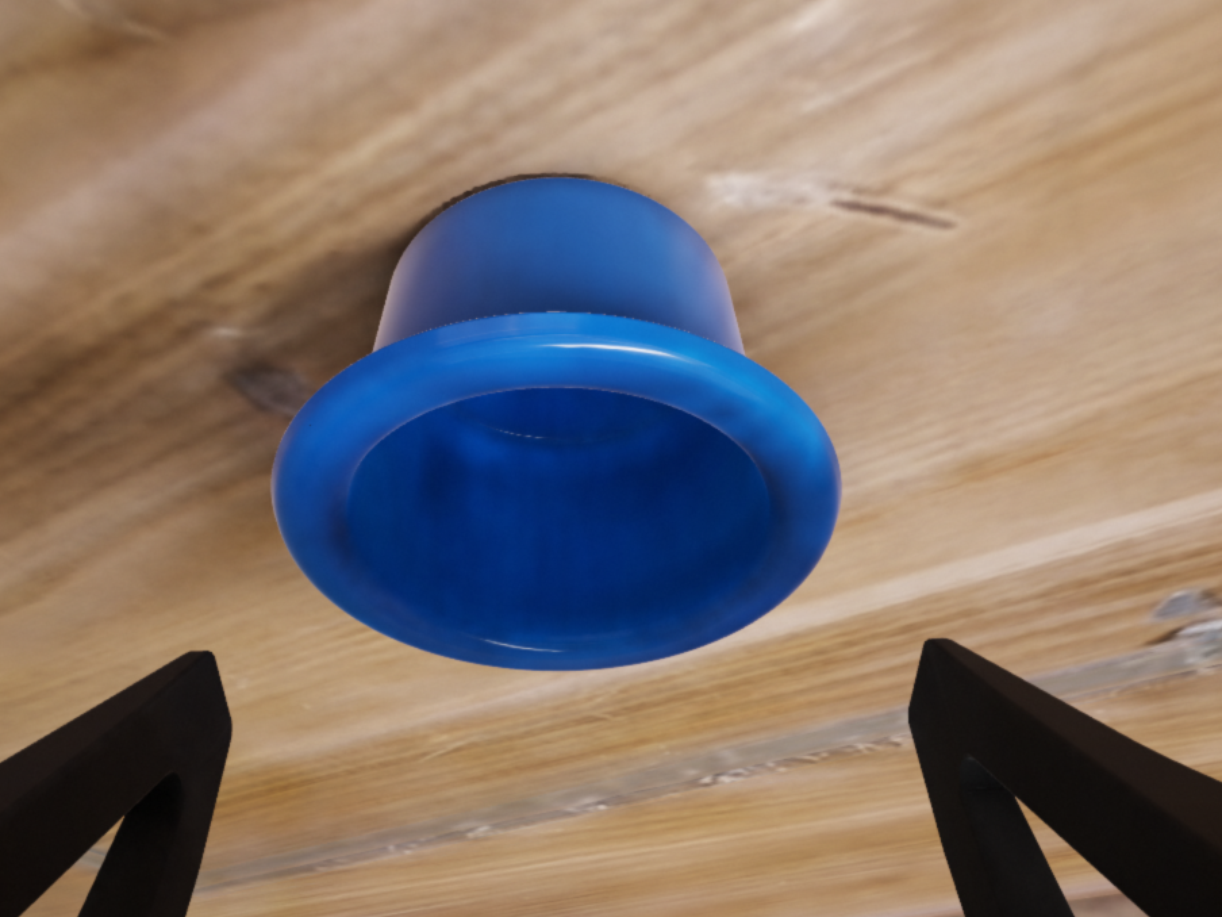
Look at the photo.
By my estimate, the blue container is 16.4 cm from the camera.
The breadth of the blue container is about 7.1 cm.
